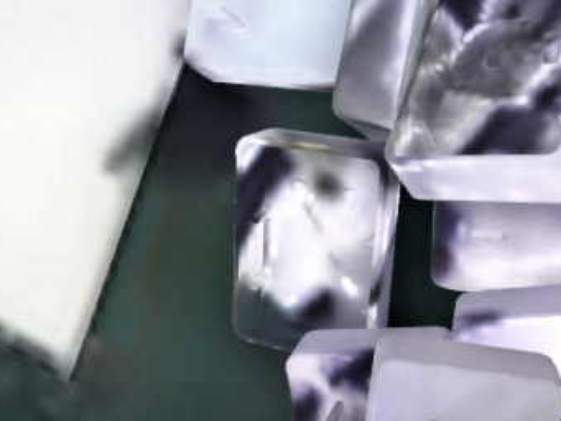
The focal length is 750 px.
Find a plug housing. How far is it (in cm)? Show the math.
Location: (329, 249)
Edges: (233, 239), (394, 242)
Apparent span = √((394 - 233)² + (242 - 239)²) = 161 px
Physical span ≈ 3.9 cm
Distance = focal length · physical span / apparent span = 750 · 3.9 / 161 = 18.2 cm
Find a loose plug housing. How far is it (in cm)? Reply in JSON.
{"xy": [486, 101], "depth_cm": 16.9}
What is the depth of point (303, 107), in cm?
20.9
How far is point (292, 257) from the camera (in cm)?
19.7
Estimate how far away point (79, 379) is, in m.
0.229
